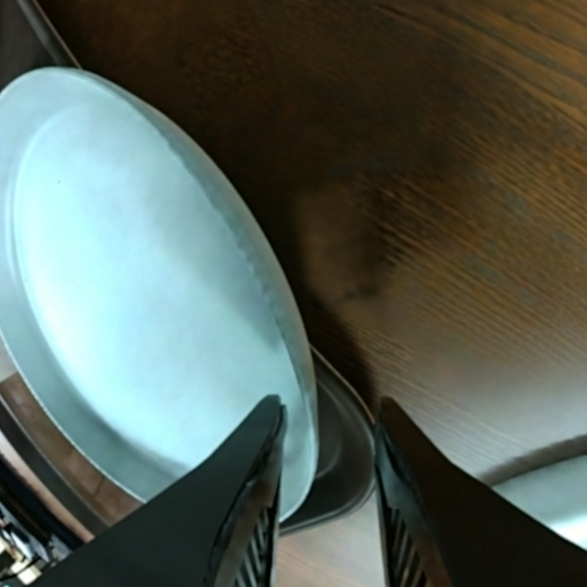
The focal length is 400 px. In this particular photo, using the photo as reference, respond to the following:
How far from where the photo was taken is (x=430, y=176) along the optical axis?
9.9 centimetres

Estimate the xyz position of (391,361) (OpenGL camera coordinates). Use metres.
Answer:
(0.031, -0.022, -0.124)

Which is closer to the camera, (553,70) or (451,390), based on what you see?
(553,70)

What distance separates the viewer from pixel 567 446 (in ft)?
0.36

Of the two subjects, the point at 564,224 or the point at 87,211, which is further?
the point at 87,211

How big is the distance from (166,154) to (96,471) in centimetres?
22.6

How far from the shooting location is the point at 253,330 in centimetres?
11.4

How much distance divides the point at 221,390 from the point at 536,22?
14.6 centimetres

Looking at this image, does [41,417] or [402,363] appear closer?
[402,363]

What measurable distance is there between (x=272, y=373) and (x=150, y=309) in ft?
0.16

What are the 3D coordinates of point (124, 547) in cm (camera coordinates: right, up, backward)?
(-2.2, -3.1, -4.1)

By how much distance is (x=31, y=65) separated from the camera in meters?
0.14

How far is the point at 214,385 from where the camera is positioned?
0.438ft

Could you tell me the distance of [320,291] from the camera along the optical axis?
0.12m

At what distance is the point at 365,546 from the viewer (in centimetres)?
16.6

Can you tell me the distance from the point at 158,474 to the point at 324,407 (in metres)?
0.10

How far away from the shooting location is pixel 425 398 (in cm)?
12.4

